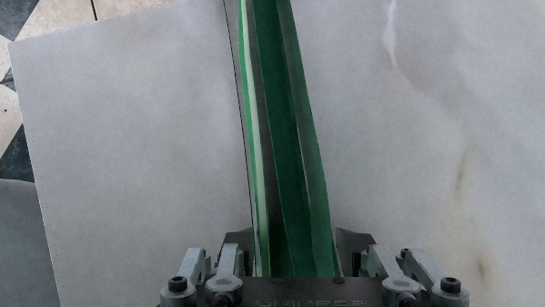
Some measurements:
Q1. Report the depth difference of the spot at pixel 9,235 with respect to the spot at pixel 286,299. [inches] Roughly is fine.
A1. 12 in behind.

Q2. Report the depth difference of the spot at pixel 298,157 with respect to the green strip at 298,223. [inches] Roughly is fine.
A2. 2 in behind.

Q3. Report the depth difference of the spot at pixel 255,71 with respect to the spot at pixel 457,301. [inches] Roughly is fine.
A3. 3 in behind.

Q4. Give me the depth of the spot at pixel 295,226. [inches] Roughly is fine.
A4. 7 in or so.

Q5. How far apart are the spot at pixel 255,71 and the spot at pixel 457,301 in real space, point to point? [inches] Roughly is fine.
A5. Roughly 5 in in a straight line.

